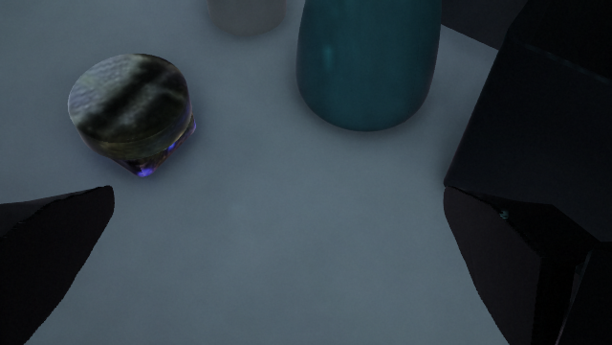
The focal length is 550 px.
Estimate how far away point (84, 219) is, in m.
0.12
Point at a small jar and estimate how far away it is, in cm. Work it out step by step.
Location: (139, 95)
Edges: (92, 67), (175, 150)
Size in the image = √((175 - 92)² + (150 - 67)²) = 117 px
Real size ≈ 6.2 cm
Distance from the camera = focal length × real size / size in the image = 550 × 6.2 / 117 = 29.1 cm
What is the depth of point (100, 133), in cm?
27.1
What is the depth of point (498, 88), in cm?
22.8
